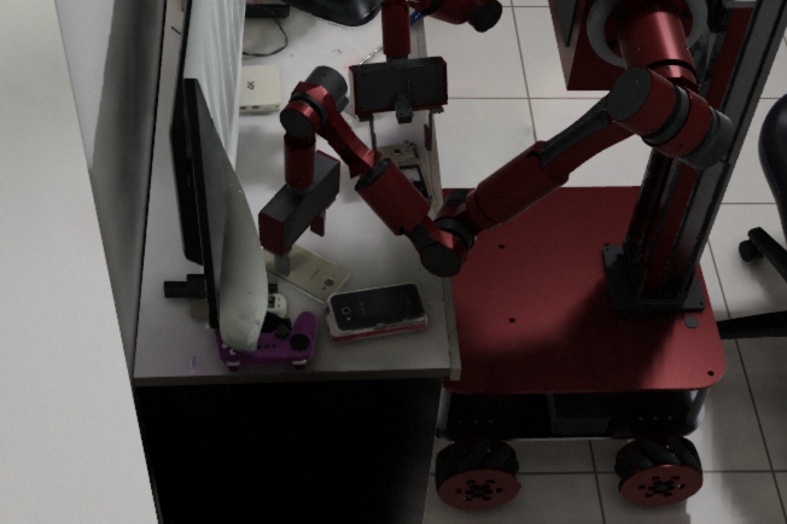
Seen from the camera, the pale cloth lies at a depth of 1.79 m.
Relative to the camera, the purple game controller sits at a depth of 1.94 m.
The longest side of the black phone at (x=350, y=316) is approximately 0.14 m.
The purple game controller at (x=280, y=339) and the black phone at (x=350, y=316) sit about 0.12 m from each other.
